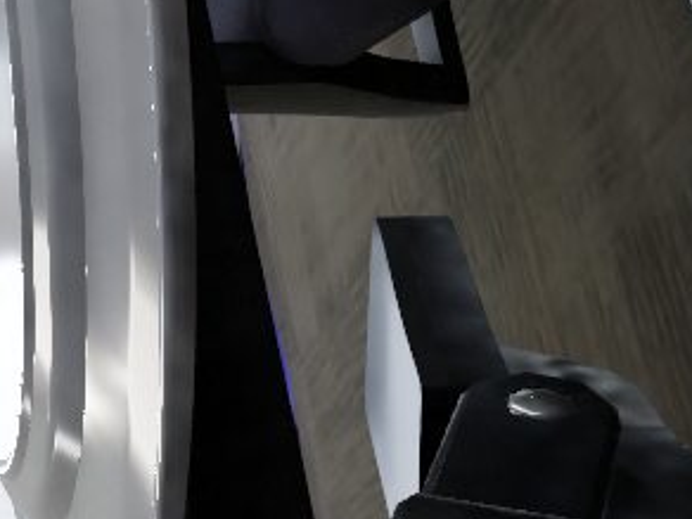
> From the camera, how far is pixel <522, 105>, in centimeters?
It's 177.1 cm away.
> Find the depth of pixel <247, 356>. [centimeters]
Its depth is about 21.2 cm.
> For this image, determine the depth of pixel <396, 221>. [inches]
I'd estimate 6.6 in.
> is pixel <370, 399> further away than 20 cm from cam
Nope.
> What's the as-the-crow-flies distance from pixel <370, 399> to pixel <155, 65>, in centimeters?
Estimated: 3.9 cm.
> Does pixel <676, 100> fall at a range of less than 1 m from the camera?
Nope.
